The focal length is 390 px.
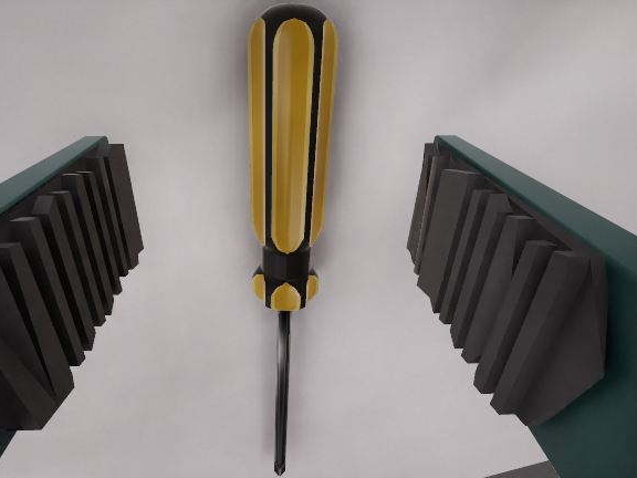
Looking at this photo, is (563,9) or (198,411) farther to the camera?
(198,411)

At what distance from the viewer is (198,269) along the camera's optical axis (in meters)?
0.12

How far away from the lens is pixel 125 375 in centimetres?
14.5

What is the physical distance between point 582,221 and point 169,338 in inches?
5.17

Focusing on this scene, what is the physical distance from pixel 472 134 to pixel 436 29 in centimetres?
3.0

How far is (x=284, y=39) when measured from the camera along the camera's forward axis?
0.08 meters

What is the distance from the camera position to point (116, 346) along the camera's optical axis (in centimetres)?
13.8

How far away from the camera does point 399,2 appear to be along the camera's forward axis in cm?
9.5

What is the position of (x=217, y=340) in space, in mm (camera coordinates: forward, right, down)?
(141, -38, 38)

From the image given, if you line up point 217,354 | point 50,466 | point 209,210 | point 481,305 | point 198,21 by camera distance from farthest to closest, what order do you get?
point 50,466 → point 217,354 → point 209,210 → point 198,21 → point 481,305

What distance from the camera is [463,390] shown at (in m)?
0.17

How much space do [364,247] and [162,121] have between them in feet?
0.24

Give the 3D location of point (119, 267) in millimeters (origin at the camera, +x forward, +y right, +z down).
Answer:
(67, -36, 5)

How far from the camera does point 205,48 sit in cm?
9.4

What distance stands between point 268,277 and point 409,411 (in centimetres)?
10.1

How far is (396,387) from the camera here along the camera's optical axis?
0.16m

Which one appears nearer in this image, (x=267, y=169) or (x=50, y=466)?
(x=267, y=169)

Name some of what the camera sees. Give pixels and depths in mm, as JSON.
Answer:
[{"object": "screwdriver", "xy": [303, 89], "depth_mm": 85}]
